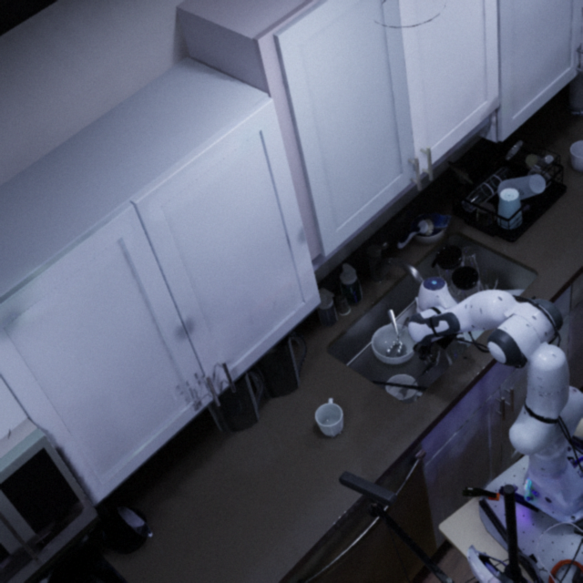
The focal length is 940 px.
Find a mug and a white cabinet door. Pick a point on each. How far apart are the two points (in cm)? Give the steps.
Mug: pixel (332, 428), depth ≈ 297.3 cm
White cabinet door: pixel (351, 181), depth ≈ 265.5 cm
Offset across the image ≈ 74.5 cm
Depth offset = 297.3 - 265.5 = 31.8 cm
Distance = √(offset across the image² + depth offset²) = √(74.5² + 31.8²) = 81.0 cm
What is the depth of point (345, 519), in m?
2.850
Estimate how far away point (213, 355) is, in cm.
254.8
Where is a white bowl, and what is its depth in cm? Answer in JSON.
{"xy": [388, 343], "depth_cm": 340.4}
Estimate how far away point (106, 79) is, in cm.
229.8
